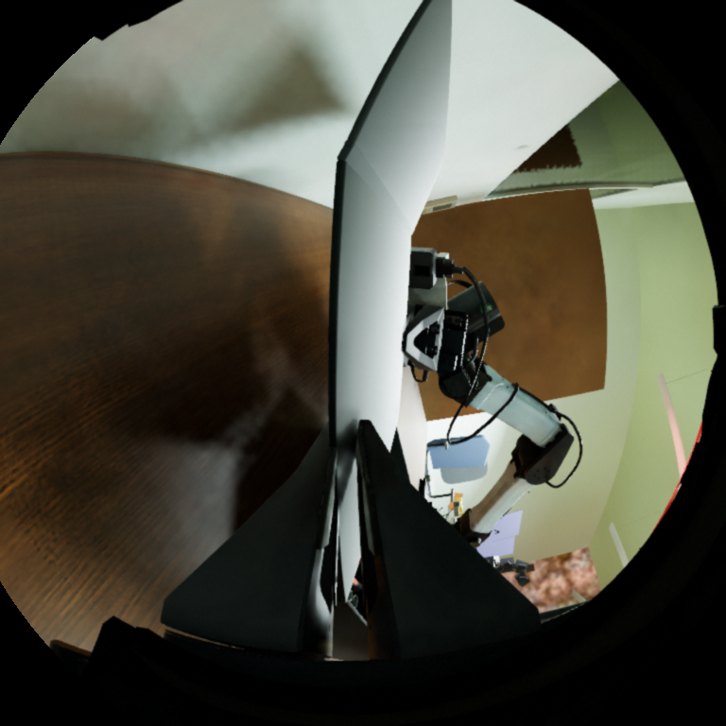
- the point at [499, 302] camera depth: 90.7 centimeters
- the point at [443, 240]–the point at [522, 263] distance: 27.7 centimeters
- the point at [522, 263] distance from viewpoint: 83.2 centimeters
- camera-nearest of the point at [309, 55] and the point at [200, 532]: The point at [309, 55]
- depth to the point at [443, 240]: 87.2 centimeters
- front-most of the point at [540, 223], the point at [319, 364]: The point at [319, 364]
